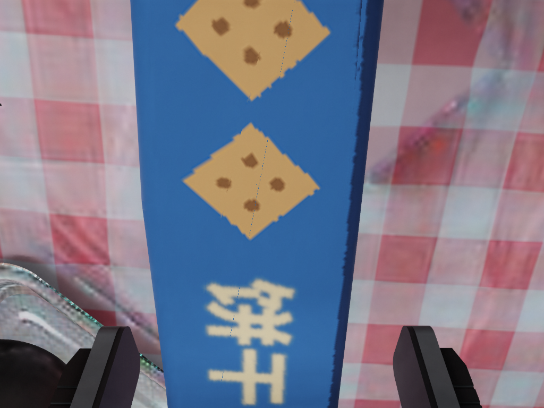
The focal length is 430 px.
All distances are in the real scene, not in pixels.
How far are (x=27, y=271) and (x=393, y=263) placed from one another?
20.7cm

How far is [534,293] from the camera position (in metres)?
0.265

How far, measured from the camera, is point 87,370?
10.5 cm

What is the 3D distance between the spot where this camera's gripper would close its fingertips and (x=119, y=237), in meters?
0.152

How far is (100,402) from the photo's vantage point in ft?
0.325

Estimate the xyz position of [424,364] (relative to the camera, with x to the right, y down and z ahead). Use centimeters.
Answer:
(3.8, 3.9, 10.6)

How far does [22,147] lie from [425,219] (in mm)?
223

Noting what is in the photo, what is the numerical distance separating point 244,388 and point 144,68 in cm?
7.8

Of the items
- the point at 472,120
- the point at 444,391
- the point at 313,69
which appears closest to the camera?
the point at 313,69

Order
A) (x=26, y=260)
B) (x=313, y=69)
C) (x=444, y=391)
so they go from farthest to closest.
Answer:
(x=26, y=260), (x=444, y=391), (x=313, y=69)

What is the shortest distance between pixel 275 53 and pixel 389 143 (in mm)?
164

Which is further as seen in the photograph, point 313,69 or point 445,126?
point 445,126

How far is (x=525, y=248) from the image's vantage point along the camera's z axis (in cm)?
25.3

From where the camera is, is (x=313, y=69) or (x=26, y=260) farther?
(x=26, y=260)

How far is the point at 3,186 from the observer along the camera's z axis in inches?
9.32

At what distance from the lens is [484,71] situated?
21.6 cm

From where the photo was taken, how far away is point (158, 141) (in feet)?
0.277

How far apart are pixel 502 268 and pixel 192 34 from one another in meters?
0.246

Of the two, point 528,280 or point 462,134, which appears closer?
point 462,134

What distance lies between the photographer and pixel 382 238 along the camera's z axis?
0.250 meters

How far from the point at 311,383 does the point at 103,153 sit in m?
0.174

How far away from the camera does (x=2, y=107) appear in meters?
0.221

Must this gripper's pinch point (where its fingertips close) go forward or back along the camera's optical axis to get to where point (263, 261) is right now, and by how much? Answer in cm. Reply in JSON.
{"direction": "back", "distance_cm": 3.1}

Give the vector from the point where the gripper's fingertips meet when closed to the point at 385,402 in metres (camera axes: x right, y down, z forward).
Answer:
(0.079, 0.098, 0.171)

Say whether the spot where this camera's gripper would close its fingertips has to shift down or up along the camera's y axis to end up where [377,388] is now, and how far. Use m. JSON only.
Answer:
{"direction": "down", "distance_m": 0.086}

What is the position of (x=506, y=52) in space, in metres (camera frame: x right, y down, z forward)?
(0.115, -0.075, 0.213)

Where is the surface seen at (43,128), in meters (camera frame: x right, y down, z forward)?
(-0.119, -0.039, 0.225)
